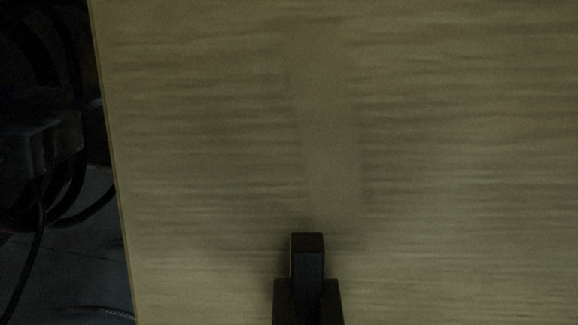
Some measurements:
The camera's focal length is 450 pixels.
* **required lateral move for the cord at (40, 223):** left
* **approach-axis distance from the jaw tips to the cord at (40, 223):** 7.7 centimetres
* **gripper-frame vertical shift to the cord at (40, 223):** down: 1.6 centimetres
